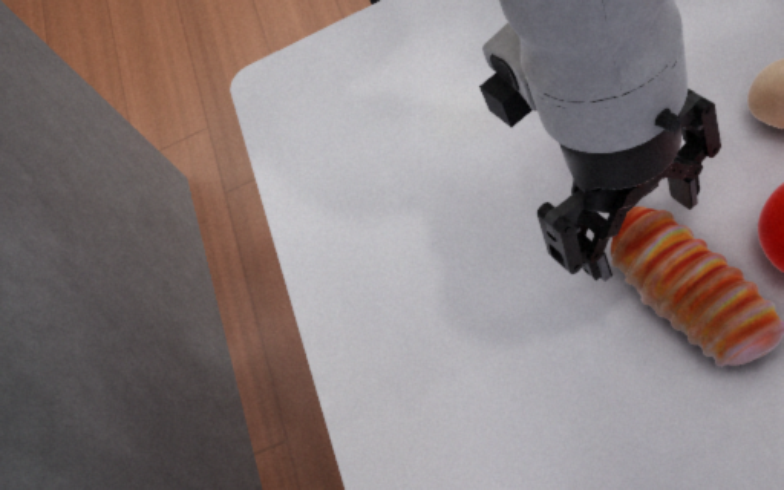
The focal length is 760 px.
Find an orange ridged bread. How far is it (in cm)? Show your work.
Pixel: (708, 307)
Edge pixels: (667, 319), (722, 255)
Span in the image = √((722 - 667)² + (319 - 255)²) = 84 px
Physical span ≈ 6.2 cm
Distance from the camera = focal length · physical span / span in the image = 760 · 6.2 / 84 = 56.1 cm
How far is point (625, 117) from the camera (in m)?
0.413
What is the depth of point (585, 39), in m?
0.368
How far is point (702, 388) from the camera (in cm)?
55.6
